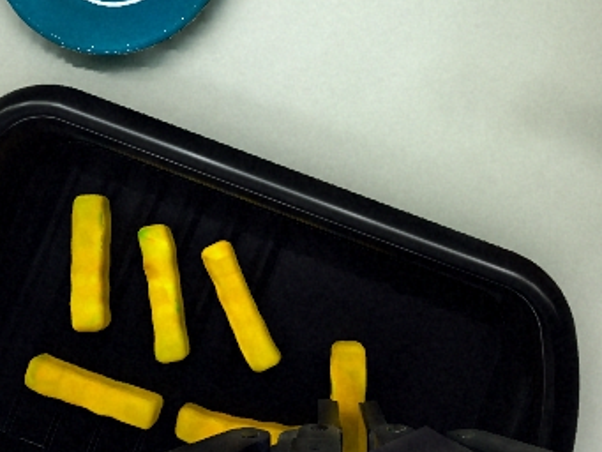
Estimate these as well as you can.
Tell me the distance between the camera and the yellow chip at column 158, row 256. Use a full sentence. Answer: The distance between the lens and the yellow chip at column 158, row 256 is 212 millimeters.
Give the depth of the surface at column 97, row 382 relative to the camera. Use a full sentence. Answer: The surface at column 97, row 382 is at a depth of 212 millimeters.
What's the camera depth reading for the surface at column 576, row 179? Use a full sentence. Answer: The camera depth at the surface at column 576, row 179 is 220 millimeters.
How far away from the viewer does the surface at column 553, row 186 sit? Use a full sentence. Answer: The photo places the surface at column 553, row 186 at a depth of 220 millimeters.
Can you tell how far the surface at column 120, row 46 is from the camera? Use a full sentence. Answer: Relative to the camera, the surface at column 120, row 46 sits at a depth of 218 millimeters.
